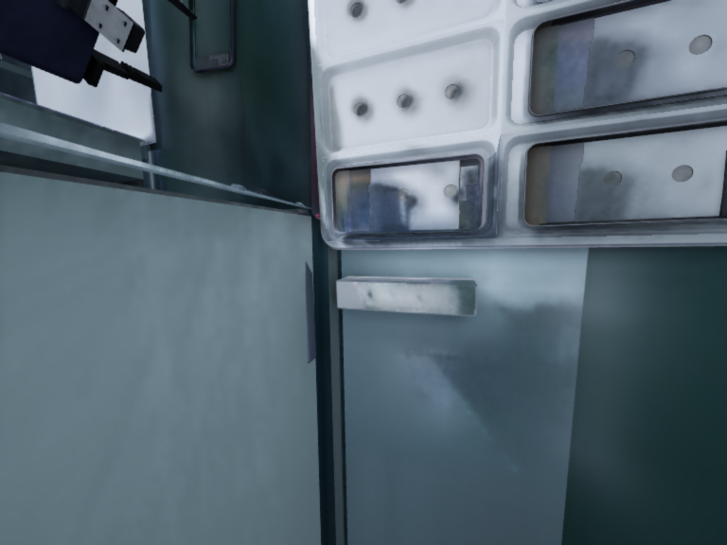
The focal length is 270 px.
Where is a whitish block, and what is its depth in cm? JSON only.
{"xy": [439, 303], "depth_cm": 29.0}
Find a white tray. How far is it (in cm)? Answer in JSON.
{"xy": [393, 100], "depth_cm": 29.1}
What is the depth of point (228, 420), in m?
0.242
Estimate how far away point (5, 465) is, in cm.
12.1
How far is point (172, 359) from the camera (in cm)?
19.2
